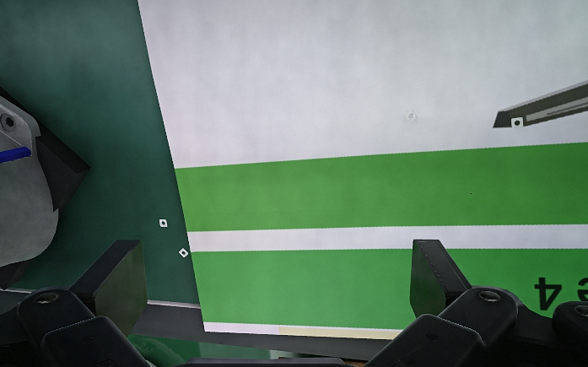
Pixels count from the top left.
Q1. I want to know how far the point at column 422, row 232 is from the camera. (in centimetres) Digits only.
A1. 37.0

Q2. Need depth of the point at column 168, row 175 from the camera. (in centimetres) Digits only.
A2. 42.3

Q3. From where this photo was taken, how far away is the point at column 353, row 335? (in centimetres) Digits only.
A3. 41.3

